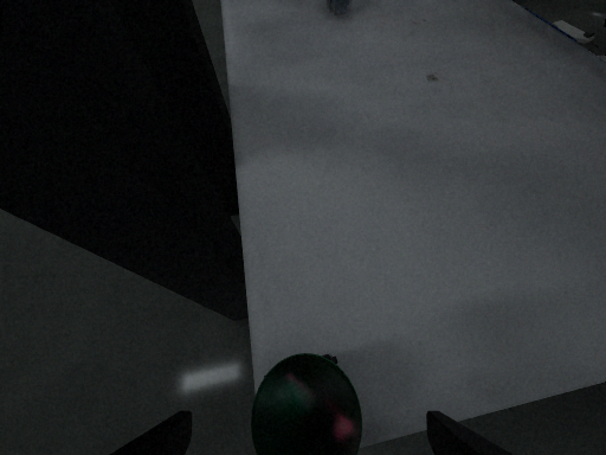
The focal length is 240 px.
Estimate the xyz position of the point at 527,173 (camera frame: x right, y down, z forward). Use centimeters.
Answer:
(22.3, -5.4, 23.5)

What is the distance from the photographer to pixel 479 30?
1.231 ft

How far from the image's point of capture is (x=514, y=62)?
0.330 metres

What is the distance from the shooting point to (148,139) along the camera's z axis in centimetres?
24.1

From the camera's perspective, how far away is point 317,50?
1.166ft

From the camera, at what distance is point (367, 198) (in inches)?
8.82

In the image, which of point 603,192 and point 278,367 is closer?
point 278,367

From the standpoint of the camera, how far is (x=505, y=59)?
1.093 feet

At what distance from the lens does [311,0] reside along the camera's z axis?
0.442 metres

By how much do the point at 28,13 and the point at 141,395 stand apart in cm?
106.1

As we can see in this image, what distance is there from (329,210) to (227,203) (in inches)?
36.57

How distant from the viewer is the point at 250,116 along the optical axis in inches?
11.21

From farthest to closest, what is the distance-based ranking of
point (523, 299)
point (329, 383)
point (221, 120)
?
point (221, 120) > point (523, 299) > point (329, 383)

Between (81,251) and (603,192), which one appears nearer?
(603,192)

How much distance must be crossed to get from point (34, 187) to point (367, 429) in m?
0.326

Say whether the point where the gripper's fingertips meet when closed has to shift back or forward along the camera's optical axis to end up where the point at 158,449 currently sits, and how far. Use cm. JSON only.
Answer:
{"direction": "back", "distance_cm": 1.9}

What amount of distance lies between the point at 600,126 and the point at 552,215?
160 mm

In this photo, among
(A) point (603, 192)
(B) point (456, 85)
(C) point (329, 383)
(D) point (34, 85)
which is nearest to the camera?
(C) point (329, 383)

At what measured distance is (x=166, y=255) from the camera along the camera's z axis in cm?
36.4

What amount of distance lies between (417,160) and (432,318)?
0.156m

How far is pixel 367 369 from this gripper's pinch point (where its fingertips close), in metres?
0.085

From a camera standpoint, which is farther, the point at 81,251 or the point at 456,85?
the point at 81,251

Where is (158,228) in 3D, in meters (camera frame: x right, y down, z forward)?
(-0.184, 0.001, 0.299)

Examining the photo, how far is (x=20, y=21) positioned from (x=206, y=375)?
0.977 meters

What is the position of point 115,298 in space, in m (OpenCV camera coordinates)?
(-0.779, 0.293, 0.980)

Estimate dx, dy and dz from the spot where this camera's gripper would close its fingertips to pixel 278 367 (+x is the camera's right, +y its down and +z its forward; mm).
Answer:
(-11, -21, 2)

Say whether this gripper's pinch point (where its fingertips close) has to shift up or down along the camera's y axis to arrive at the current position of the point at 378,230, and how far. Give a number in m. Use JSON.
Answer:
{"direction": "up", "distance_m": 0.071}
